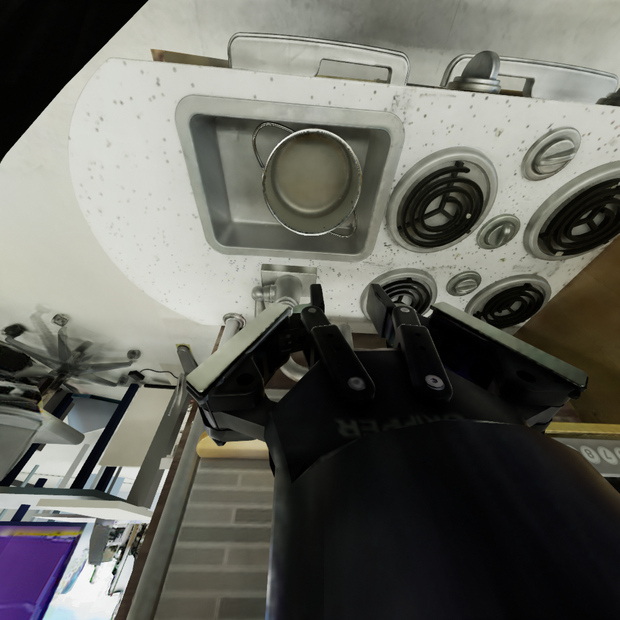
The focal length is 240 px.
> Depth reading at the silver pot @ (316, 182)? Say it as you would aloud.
three hundred sixty-one millimetres
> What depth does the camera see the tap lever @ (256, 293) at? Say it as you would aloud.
three hundred sixty-eight millimetres
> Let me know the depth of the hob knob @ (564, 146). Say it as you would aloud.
two hundred sixty-two millimetres
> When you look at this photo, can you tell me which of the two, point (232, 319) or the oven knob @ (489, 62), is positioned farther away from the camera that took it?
point (232, 319)
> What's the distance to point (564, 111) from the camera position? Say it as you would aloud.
two hundred fifty millimetres
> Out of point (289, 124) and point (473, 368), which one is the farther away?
point (289, 124)
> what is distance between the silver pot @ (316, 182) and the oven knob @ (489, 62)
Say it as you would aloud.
two hundred twenty-one millimetres
